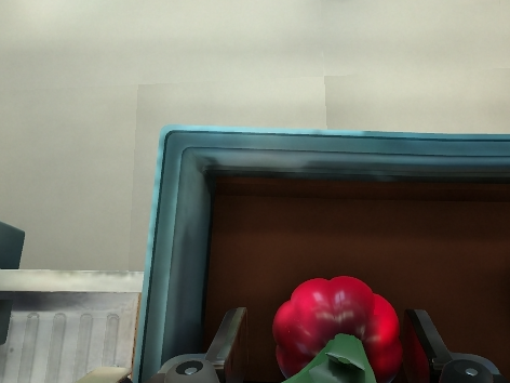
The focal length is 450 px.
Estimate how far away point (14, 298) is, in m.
0.315
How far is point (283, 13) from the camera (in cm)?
101.2
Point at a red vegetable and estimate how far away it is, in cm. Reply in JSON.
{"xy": [343, 330], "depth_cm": 14.1}
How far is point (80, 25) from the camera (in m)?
1.010
